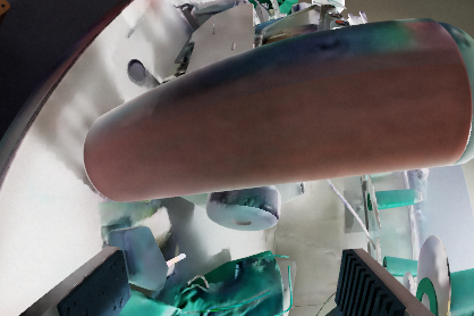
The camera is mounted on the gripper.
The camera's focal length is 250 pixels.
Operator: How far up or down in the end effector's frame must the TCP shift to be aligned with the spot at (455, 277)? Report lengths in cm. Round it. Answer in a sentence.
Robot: The TCP, moving up or down in the gripper's own frame to center on the spot at (455, 277), needs to go 6 cm down.
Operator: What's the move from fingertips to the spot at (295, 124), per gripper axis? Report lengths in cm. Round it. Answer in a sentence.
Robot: The hand-frame displacement from the fingertips to the spot at (295, 124) is 3 cm to the right, 6 cm up and 2 cm forward.
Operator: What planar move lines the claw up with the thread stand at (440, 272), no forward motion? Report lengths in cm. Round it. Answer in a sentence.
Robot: The planar move that aligns the end effector with the thread stand at (440, 272) is 17 cm to the right and 5 cm down.
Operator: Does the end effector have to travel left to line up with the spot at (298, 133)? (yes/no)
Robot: No
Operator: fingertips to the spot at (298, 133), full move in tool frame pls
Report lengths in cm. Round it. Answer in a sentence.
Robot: In the gripper frame, the offset from the fingertips to the spot at (298, 133) is 3 cm to the right, 6 cm up and 2 cm forward.
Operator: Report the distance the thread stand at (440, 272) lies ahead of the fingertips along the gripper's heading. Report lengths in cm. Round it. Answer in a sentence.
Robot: The thread stand at (440, 272) lies ahead of the gripper tips, along the gripper axis, by 6 cm.
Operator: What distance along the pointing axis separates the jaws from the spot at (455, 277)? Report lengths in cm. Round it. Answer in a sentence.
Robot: Along the gripper's pointing direction, the spot at (455, 277) lies ahead of the fingertips by 7 cm.
